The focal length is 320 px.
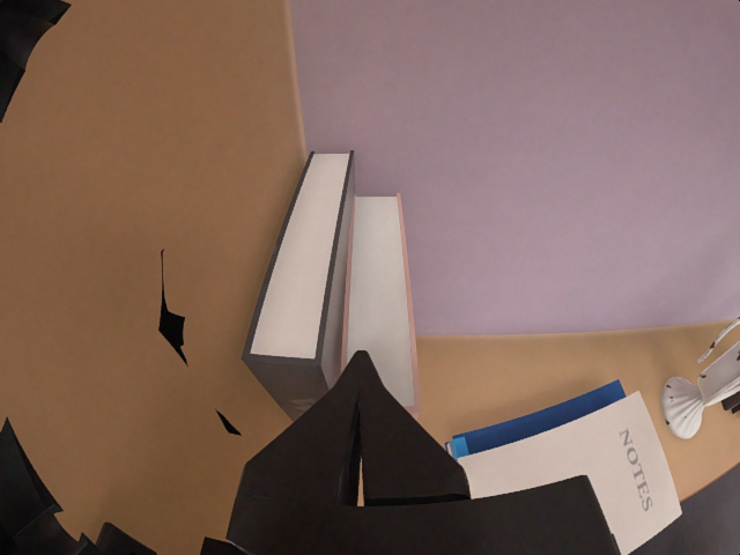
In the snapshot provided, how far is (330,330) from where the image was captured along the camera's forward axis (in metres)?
0.133

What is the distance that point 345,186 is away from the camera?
18.4 centimetres

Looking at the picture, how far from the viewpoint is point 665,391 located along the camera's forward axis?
320 millimetres

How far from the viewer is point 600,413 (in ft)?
0.833

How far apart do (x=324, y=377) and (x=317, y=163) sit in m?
0.146

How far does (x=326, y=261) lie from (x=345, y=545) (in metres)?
0.119

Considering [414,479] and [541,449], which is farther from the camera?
[541,449]

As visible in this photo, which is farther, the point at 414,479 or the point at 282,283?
the point at 282,283

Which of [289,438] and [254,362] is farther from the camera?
[254,362]

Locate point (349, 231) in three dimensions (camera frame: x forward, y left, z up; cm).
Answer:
(20.5, 1.3, 3.0)

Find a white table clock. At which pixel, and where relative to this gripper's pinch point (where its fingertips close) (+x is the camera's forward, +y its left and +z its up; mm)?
[685, 423], offset (145, -477, -186)

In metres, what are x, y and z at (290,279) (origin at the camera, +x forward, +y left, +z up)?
(0.139, 0.035, -0.001)

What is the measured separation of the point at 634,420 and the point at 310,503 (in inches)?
14.77

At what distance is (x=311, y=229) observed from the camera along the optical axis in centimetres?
16.1

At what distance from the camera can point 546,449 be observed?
0.798ft

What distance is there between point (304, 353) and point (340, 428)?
0.172ft

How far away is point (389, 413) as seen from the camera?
0.242 ft

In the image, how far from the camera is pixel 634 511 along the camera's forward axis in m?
0.173
